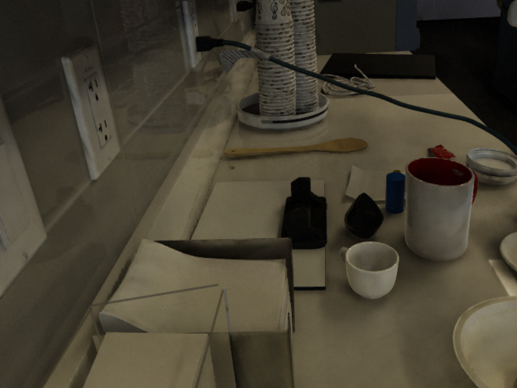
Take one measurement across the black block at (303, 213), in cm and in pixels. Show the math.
True span ≈ 6.5 cm
Edge pixels: (284, 213), (326, 213)
Apparent span = 326 − 284 = 42 px
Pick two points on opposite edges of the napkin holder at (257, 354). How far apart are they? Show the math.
True span ≈ 4.8 cm
Edge pixels: (235, 357), (293, 350)
Apparent span = √((293 − 235)² + (357 − 350)²) = 58 px
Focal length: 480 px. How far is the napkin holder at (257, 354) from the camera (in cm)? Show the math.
Distance from the camera = focal length × true span / apparent span = 480 × 4.8 / 58 = 39.7 cm
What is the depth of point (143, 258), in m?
0.470
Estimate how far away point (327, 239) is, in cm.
70.4
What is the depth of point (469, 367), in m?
0.413
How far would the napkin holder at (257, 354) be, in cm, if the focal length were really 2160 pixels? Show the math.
Distance from the camera = focal length × true span / apparent span = 2160 × 4.8 / 58 = 178.8 cm
